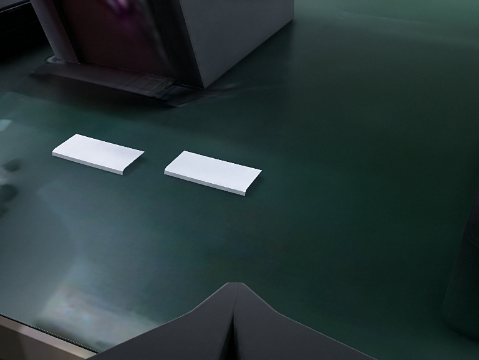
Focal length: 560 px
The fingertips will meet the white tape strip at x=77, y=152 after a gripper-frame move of 7.9 cm left, 1.1 cm down and 15.8 cm forward.
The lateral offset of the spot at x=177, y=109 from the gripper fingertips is 3.5 cm left.
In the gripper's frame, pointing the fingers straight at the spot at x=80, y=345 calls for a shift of 5.1 cm left and 4.3 cm down.
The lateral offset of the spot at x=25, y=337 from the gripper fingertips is 7.0 cm left.
